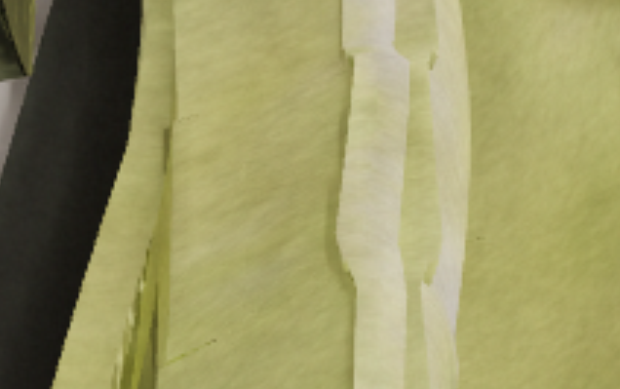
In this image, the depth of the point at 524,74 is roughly 60.6 centimetres.
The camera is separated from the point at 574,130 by 59.5 centimetres.
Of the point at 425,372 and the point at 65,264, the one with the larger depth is the point at 65,264.
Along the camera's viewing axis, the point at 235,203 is 55.1 centimetres out.
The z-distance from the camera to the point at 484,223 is 59.4 centimetres.
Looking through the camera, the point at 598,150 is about 59.0 centimetres away.
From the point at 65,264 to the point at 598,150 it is 8.1 centimetres.
